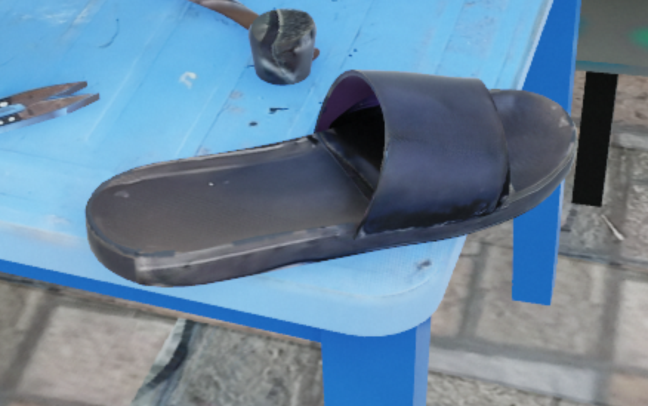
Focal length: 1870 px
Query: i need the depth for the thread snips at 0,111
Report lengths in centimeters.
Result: 111.2 cm
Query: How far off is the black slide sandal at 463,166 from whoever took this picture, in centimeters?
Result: 99.6 cm
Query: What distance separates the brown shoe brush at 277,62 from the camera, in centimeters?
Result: 112.5 cm
